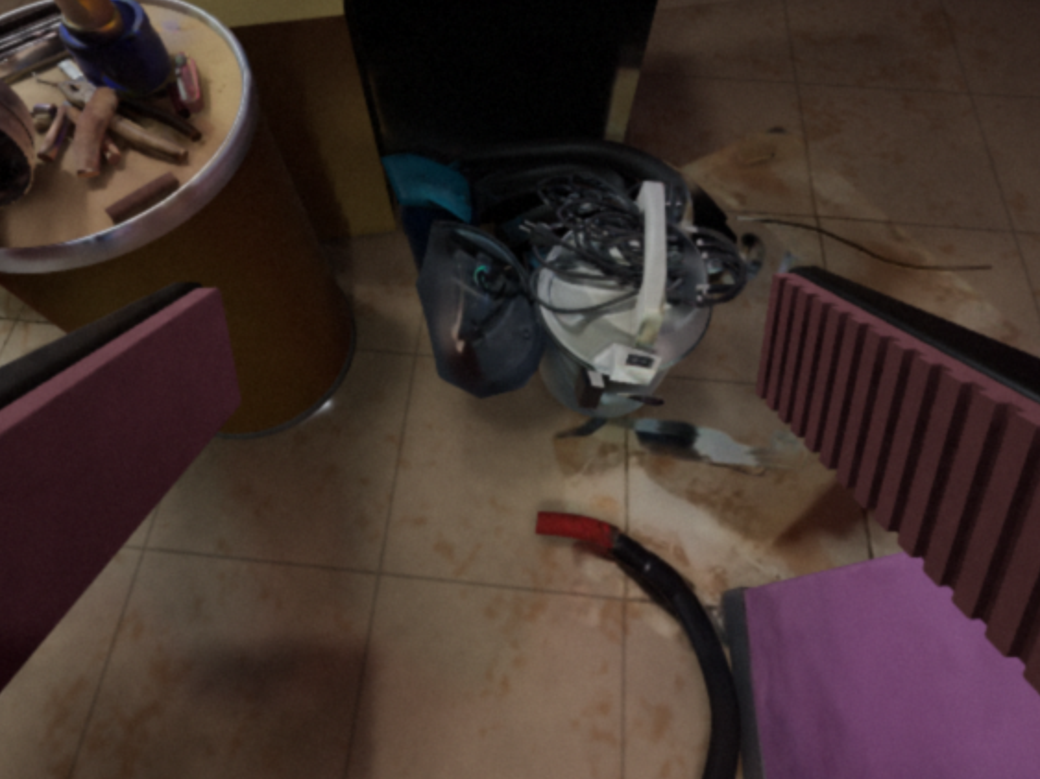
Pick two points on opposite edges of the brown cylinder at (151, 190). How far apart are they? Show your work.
Physical size ≈ 7.3 cm
Endpoints: (109, 214), (175, 177)
Apparent size = √((175 − 109)² + (214 − 177)²) = 76 px
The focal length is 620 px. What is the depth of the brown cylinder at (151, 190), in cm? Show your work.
Distance from the camera = focal length × physical size ÷ apparent size = 620 × 7.3 ÷ 76 = 59.6 cm
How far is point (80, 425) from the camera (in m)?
0.060
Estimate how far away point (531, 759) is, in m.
0.914
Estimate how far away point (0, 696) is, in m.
0.957
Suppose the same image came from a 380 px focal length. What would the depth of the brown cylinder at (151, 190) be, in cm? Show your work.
Distance from the camera = focal length × physical size ÷ apparent size = 380 × 7.3 ÷ 76 = 36.5 cm
